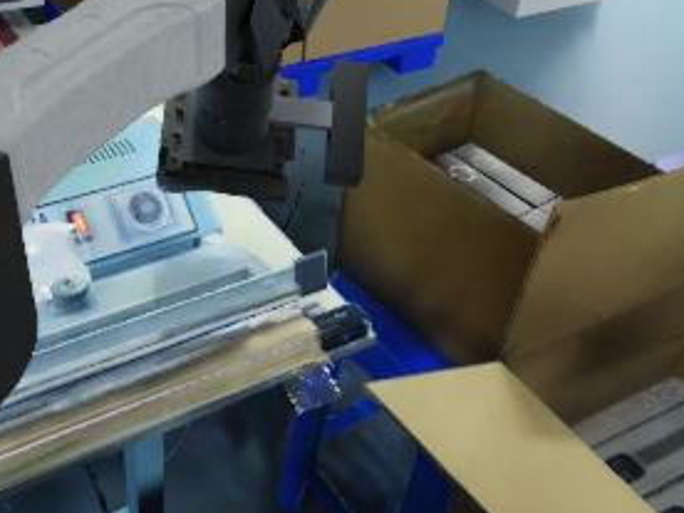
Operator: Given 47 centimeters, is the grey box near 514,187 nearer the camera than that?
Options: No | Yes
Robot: No
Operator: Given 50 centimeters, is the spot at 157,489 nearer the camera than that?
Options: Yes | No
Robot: No
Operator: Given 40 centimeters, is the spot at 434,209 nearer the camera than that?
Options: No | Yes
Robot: No
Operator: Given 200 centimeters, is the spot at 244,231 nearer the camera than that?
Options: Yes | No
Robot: Yes
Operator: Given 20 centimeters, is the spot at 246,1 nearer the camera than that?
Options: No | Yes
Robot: No
